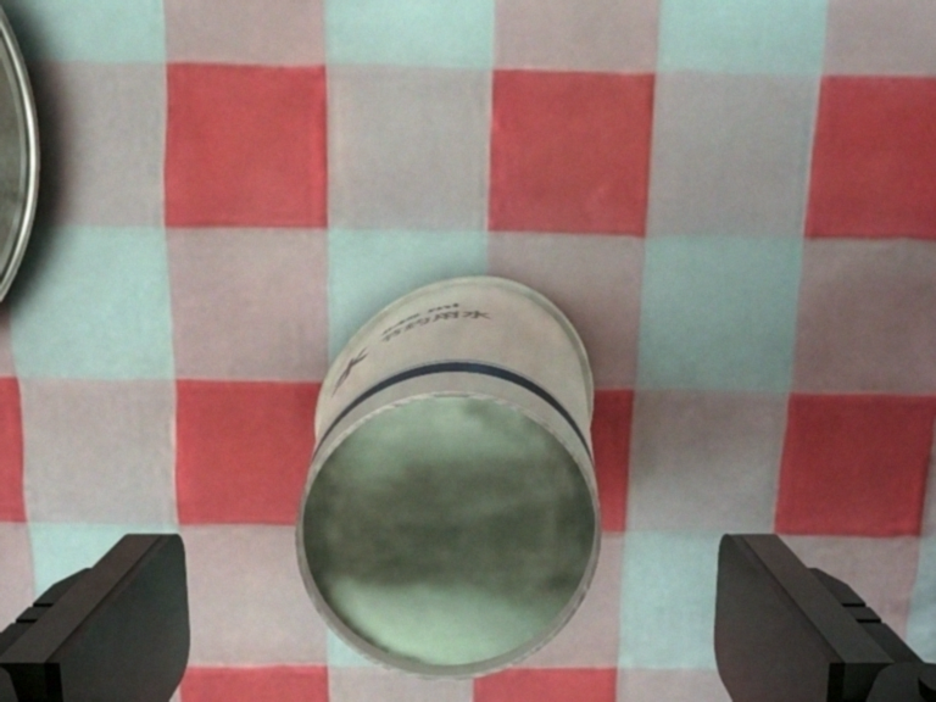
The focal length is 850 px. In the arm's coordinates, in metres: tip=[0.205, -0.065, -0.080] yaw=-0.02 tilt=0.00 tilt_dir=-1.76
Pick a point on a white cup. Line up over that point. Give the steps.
White cup: pixel (433, 411)
Going straight down, the gripper lands at: (454, 532)
Offset right in the picture ≈ -0.003 m
Offset up in the picture ≈ 0.022 m
Picture right, in the arm's axes = (cos(yaw), sin(yaw)) = (cos(-0.02), sin(-0.02)) = (1.000, -0.020)
Picture up, in the arm's axes = (-sin(yaw), cos(yaw)) = (0.020, 1.000)
Move = offset right × picture right + offset up × picture up = -0.003 × (1.000, -0.020) + 0.022 × (0.020, 1.000) = (-0.003, 0.022) m
Target = tip + move = (0.205, -0.065) + (-0.003, 0.022) = (0.202, -0.043) m
Length of the move = √((-0.003)² + 0.022²) = 0.022 m
Lined up before moving (within 0.02 m)? 0.022 ≥ 0.02, so no
